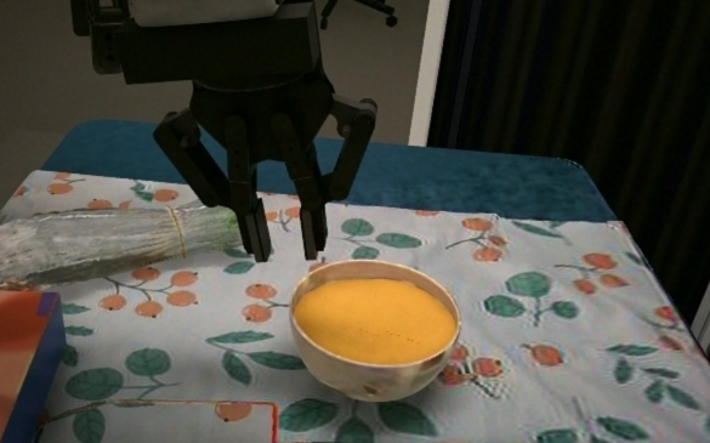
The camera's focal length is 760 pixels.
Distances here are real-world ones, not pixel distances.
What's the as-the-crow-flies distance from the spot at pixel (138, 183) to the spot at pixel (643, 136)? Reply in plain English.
Estimated: 61.8 centimeters.

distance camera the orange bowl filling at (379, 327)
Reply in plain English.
Roughly 52.8 centimeters.

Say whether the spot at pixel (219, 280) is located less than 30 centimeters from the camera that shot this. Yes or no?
no

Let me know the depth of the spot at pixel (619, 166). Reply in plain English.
That's 98.5 centimeters.

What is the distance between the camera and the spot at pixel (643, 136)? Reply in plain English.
Somewhere near 95.5 centimeters.

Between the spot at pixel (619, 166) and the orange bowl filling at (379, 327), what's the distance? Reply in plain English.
I'd say 58.0 centimeters.

